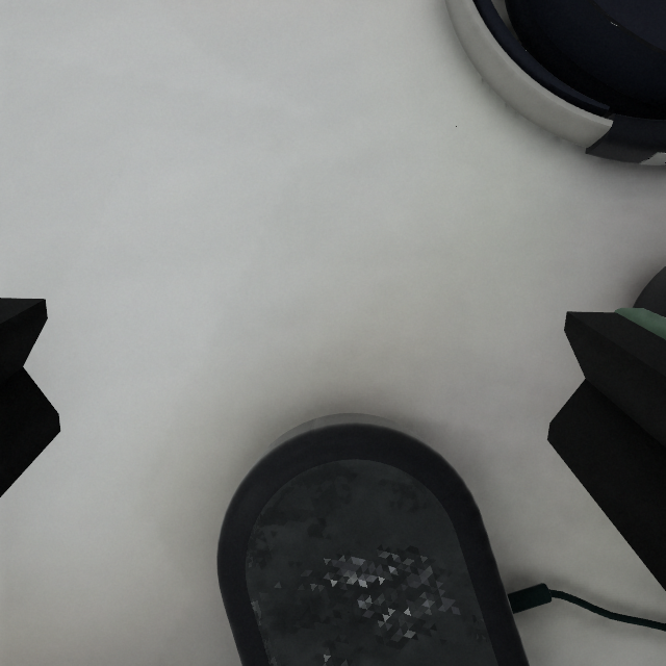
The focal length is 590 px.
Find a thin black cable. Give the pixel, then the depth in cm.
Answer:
(587,606), 21.6 cm

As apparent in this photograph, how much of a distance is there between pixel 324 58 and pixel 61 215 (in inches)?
4.74

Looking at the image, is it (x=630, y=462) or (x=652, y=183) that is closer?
(x=630, y=462)

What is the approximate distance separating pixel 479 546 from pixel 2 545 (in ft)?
0.585

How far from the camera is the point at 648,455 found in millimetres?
72

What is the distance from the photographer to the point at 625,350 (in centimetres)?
7.2

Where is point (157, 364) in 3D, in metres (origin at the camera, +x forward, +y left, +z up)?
(0.230, 0.068, -0.012)

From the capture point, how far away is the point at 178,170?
0.766 feet

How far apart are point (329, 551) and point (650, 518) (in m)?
0.135

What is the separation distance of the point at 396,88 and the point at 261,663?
0.209 m

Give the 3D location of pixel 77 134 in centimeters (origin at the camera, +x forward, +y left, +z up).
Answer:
(23.4, 10.1, 7.8)

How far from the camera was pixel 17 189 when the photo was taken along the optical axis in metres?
0.233

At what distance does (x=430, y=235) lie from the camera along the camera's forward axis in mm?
232

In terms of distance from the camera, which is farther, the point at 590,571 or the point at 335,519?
the point at 590,571

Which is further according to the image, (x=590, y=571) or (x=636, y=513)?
(x=590, y=571)

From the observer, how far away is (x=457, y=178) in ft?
0.765

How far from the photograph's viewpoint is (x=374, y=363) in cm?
23.0

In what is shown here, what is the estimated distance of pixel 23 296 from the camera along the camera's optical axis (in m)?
0.232
